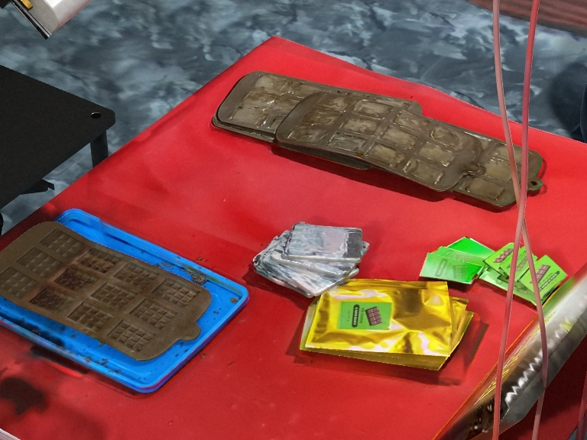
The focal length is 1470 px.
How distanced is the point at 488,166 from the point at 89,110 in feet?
1.535

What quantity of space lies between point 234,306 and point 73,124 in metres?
0.406

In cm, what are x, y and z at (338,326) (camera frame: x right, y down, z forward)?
(4.1, 9.6, 132.7)

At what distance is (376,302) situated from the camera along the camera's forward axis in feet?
4.431

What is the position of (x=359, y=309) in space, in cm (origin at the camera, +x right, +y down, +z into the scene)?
(6.0, 8.2, 134.4)

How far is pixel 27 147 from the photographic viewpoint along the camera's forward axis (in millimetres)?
1630

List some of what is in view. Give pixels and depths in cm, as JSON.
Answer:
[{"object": "gold pouch", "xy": [357, 326], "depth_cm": 132.5}, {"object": "foil wrapped bar", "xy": [323, 281], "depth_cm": 137.7}, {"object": "filled mold", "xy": [450, 147], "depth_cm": 154.7}, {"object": "brown chocolate mold", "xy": [144, 315], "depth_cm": 135.4}, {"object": "label", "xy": [454, 266], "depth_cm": 141.0}]

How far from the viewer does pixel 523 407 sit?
1096 millimetres

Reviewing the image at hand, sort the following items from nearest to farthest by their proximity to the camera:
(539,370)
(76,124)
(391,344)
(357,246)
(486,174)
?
1. (539,370)
2. (391,344)
3. (357,246)
4. (486,174)
5. (76,124)

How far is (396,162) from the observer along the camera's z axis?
1.519 m

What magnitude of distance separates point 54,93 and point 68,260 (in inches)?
13.97

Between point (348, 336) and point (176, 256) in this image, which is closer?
point (348, 336)

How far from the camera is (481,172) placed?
152.8cm

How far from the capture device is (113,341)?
4.340 ft

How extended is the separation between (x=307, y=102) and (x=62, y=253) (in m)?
0.342

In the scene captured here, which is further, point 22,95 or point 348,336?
point 22,95

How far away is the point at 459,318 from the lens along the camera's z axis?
134.0 centimetres

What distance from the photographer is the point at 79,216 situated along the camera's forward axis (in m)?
1.475
